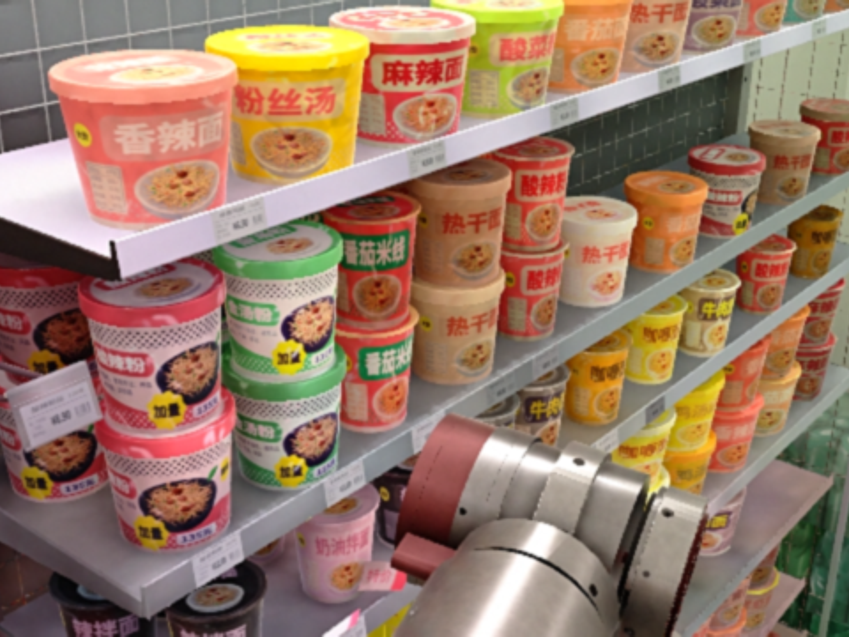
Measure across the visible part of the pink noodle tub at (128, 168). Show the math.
Actual size ≈ 11.4 cm
Opposite edges: (68, 139), (229, 139)
Size in pixels = 229 − 68 = 161 px
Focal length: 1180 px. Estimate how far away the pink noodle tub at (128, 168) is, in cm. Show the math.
Depth = focal length × actual size ÷ size in pixels = 1180 × 11.4 ÷ 161 = 83.6 cm
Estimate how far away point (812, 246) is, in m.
2.017
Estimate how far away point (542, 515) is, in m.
0.624
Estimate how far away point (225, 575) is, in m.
1.074
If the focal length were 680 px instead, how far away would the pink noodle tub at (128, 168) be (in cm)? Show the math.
Depth = focal length × actual size ÷ size in pixels = 680 × 11.4 ÷ 161 = 48.1 cm
